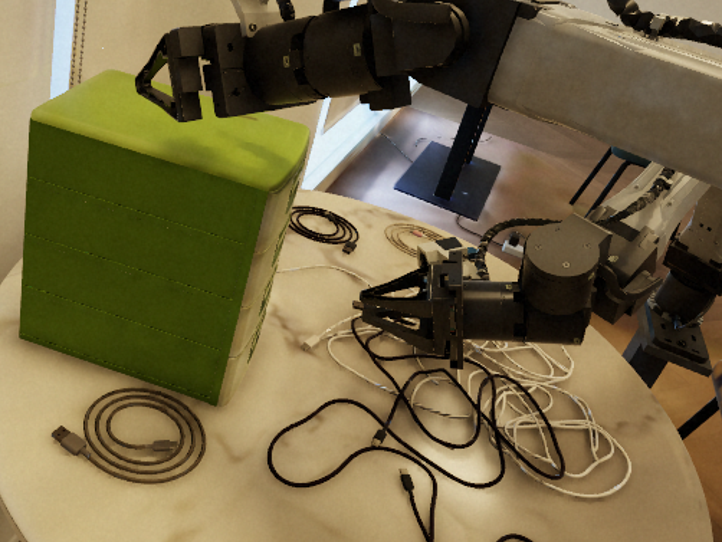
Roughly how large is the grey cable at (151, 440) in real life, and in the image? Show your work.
Real span ≈ 11.6 cm
Endpoints: (87, 409), (198, 464)
Apparent span = √((198 − 87)² + (464 − 409)²) = 124 px
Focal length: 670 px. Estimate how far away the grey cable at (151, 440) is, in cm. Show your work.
Depth = focal length × real span ÷ apparent span = 670 × 11.6 ÷ 124 = 62.7 cm
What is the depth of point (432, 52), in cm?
35.1
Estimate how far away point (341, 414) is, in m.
0.687
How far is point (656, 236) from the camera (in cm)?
61.4
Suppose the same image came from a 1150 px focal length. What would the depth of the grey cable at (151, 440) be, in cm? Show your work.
Depth = focal length × real span ÷ apparent span = 1150 × 11.6 ÷ 124 = 107.6 cm
